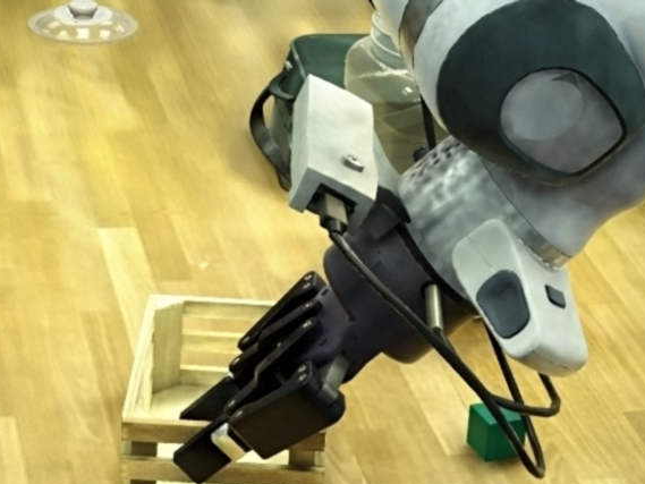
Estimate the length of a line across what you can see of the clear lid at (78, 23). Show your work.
Real size: about 9.6 cm
Opposite edges: (27, 23), (138, 23)
Size in the image = 138 - 27 = 111 px
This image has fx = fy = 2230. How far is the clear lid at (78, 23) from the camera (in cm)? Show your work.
Depth = focal length * real size / size in the image = 2230 * 9.6 / 111 = 192.9 cm
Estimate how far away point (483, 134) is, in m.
1.013
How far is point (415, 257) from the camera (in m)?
1.102
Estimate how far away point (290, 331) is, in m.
1.168
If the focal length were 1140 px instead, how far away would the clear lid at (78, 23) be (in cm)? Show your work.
Depth = focal length * real size / size in the image = 1140 * 9.6 / 111 = 98.6 cm
